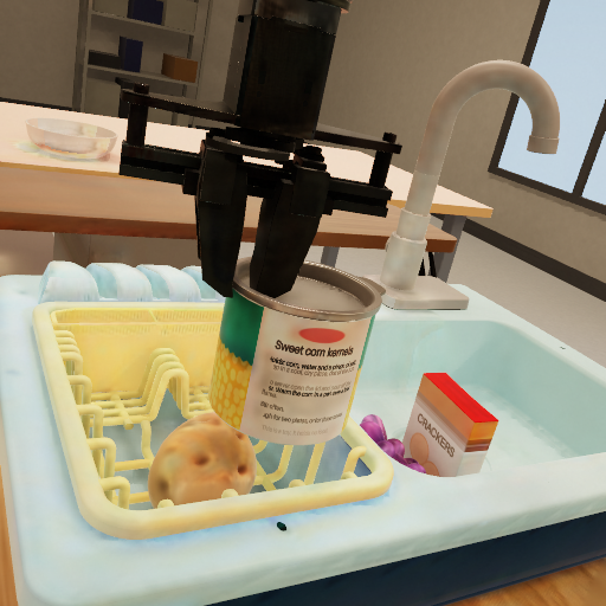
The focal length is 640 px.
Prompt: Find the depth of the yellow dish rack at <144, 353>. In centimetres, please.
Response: roughly 36.1 centimetres

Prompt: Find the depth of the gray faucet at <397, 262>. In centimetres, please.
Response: roughly 49.0 centimetres

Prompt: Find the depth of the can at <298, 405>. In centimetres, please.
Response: roughly 24.1 centimetres

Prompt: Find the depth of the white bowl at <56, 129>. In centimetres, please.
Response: roughly 126.3 centimetres

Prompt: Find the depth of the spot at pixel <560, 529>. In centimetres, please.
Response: roughly 33.3 centimetres

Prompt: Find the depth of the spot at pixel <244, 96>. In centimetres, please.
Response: roughly 21.2 centimetres

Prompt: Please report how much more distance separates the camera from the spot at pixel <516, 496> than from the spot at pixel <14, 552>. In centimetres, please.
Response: roughly 7.6 centimetres

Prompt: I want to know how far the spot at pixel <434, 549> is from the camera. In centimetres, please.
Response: roughly 25.7 centimetres

